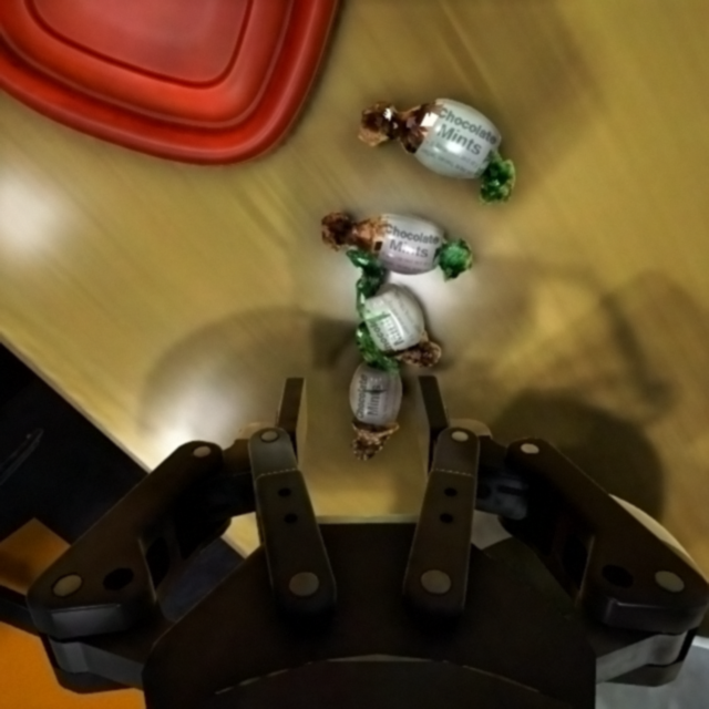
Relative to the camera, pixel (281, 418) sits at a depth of 0.168 meters.
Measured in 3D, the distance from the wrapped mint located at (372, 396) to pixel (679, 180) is 0.130 meters.
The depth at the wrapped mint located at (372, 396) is 0.201 meters.
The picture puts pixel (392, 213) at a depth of 0.180 meters.
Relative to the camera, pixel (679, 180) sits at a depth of 0.183 meters.
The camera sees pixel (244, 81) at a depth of 0.166 meters.
